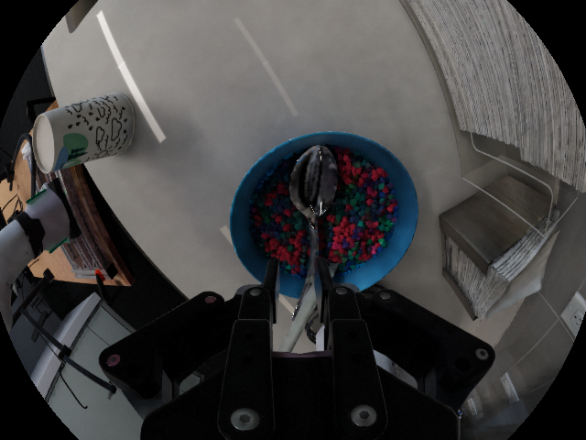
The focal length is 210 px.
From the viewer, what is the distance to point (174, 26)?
0.136 meters

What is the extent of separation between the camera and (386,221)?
201mm

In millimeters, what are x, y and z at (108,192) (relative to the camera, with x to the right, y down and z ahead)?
(-275, -40, 229)

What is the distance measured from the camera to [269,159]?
0.158 metres

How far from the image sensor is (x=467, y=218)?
0.211 metres

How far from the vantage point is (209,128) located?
0.199 metres

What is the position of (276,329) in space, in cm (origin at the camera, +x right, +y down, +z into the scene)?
(-3.0, 20.8, 36.4)

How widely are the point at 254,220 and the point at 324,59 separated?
17.8 centimetres

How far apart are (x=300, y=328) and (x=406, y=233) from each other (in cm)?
13.8

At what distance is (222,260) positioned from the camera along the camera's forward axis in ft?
0.927

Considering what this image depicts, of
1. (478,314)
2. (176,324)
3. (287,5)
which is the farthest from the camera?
(478,314)

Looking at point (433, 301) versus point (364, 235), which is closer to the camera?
point (364, 235)

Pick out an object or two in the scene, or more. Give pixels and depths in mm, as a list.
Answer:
- blue bowl (372,274): 218 mm
- metal napkin holder (472,220): 203 mm
- utensil (303,311): 190 mm
- spoon (314,193): 192 mm
- white paper cup (92,134): 130 mm

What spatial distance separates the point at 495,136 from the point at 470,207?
0.120m

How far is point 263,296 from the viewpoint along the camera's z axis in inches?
3.24

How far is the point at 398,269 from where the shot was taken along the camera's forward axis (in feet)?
0.962

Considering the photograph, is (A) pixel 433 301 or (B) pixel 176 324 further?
(A) pixel 433 301

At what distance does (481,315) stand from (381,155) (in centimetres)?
28.2
